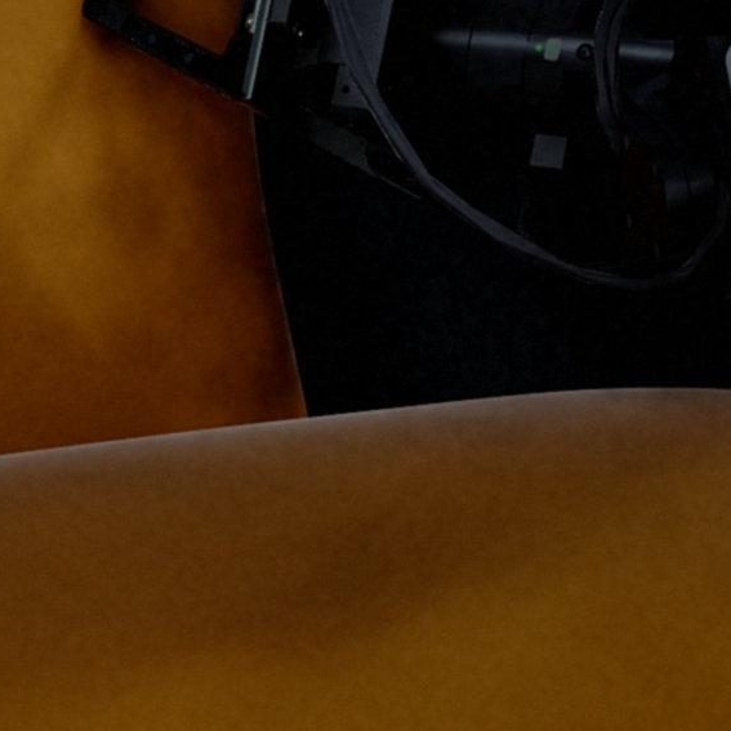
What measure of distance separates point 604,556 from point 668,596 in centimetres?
2.4

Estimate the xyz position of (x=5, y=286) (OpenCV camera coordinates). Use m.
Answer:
(-0.106, -0.023, 0.786)

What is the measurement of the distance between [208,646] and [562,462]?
113 millimetres

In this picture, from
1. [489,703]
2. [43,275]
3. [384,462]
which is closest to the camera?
[489,703]

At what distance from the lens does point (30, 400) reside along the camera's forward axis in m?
0.79

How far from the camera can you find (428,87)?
2.535ft

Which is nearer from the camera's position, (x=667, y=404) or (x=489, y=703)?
(x=489, y=703)

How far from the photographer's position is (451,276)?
3.024ft

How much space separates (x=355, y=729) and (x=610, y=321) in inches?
14.96

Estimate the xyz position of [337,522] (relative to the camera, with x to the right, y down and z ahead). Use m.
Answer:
(-0.007, 0.037, 0.622)

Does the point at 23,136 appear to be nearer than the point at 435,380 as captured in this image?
Yes

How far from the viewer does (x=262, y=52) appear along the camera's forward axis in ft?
2.44

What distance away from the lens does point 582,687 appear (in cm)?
54.5

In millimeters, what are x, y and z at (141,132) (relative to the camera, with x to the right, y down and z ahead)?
(-67, -70, 805)

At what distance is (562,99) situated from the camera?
0.76 metres

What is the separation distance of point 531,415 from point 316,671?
0.475ft

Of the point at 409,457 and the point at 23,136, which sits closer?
the point at 409,457

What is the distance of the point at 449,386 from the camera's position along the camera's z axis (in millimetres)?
911

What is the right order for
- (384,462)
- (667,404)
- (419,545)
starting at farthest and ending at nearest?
(667,404) → (384,462) → (419,545)

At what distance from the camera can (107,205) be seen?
0.80 metres

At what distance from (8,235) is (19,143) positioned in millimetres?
27

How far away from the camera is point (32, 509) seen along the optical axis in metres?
0.65
